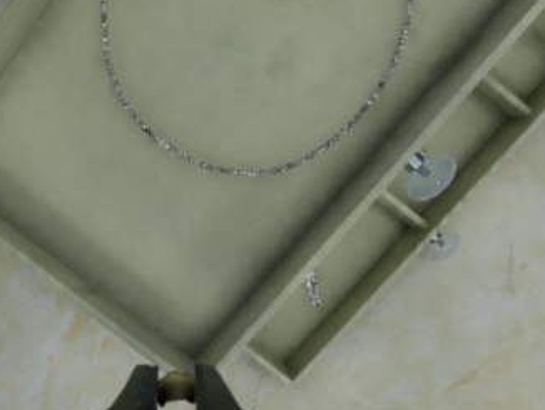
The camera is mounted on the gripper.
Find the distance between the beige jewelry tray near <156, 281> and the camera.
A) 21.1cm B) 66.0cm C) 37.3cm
A)
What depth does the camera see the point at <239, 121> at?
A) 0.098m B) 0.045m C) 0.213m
C)
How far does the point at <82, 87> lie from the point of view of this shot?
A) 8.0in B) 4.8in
A)
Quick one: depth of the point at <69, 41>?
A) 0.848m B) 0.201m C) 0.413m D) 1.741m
B)
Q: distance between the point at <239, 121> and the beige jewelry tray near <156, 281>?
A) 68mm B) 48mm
A)
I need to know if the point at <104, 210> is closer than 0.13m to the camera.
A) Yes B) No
B)
